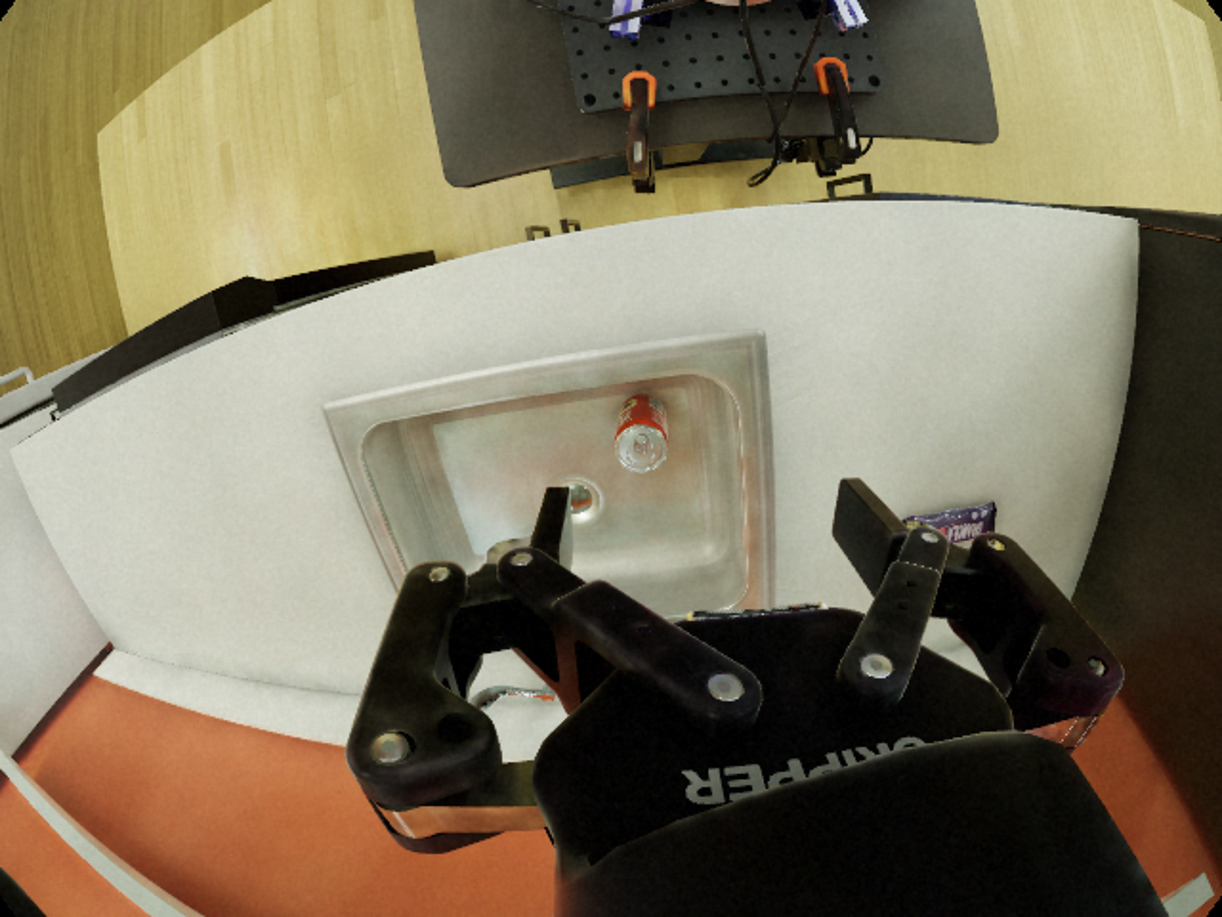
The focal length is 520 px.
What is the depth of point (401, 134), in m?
1.127
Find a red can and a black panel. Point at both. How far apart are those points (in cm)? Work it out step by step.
Red can: at (646, 413), depth ≈ 54.2 cm
Black panel: at (258, 304), depth ≈ 58.2 cm
Gap across the image ≈ 55.3 cm
Depth gap = 58.2 - 54.2 = 4.0 cm
Distance = sqrt(gap across the image^2 + depth gap^2) = sqrt(55.3^2 + 4.0^2) = 55.4 cm
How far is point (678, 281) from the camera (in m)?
0.447
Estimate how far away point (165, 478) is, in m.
0.598
